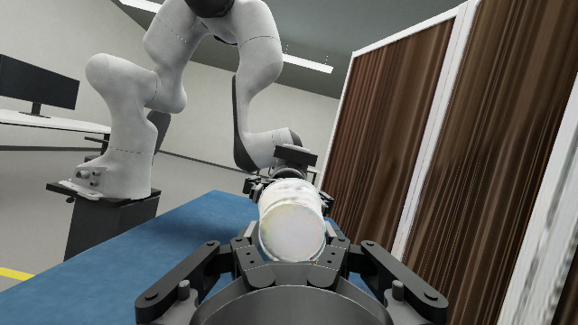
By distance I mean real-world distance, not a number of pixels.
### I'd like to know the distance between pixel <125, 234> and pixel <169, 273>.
approx. 17.2 inches

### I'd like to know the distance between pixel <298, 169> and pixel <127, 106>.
approx. 19.7 inches

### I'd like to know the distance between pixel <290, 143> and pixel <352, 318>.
approx. 16.7 inches

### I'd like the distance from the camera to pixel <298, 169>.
approx. 16.3 inches

